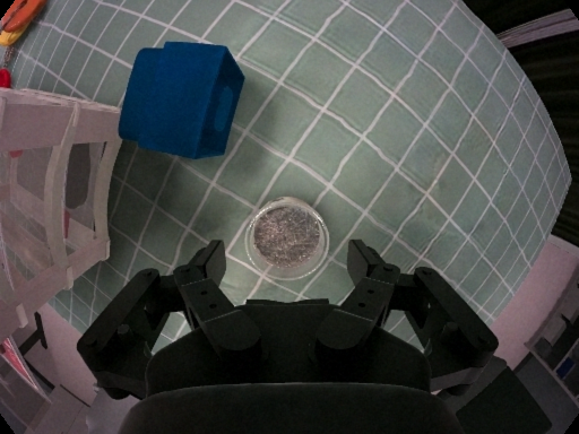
[request] How far back from the lens is the blue block near (165, 84)? Answer in centimetres. Digits only.
[reply] 10.5
[request] What's the camera's distance to the surface at (355, 318)? Answer in centimetres. Digits only.
[reply] 6.2
[request] Next, the distance between the blue block near (165, 84) and the surface at (199, 87). Answer in centimetres. Digits only.
[reply] 2.1
[request] how far away is the surface at (207, 294) from the camera in this shot
Answer in centimetres. Digits only.
[reply] 7.7
[request] Identify whichever of the surface at (199, 87) and the surface at (102, 224) lies farther from the camera.
[reply] surface at (102, 224)
[request] I want the depth gap: how far behind the surface at (369, 285) is the surface at (135, 107)? Answer in centimetres. Digits only.
[reply] 2.6
